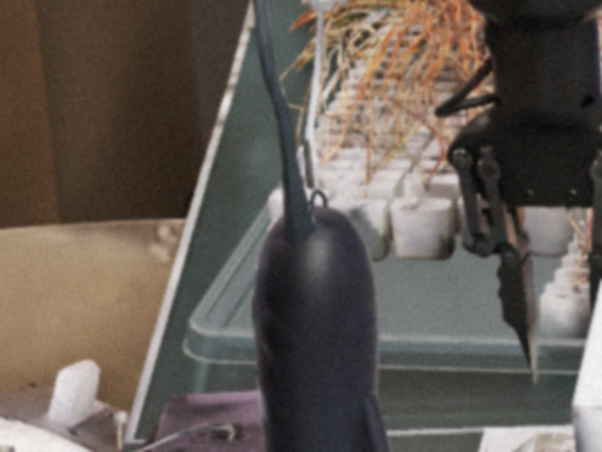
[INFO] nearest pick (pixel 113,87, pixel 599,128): pixel 599,128
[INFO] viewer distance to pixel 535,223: 8.3 feet
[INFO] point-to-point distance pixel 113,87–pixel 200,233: 5.7 feet
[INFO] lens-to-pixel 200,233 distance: 8.6 feet
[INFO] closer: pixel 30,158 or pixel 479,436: pixel 479,436
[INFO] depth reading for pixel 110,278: 9.6 feet
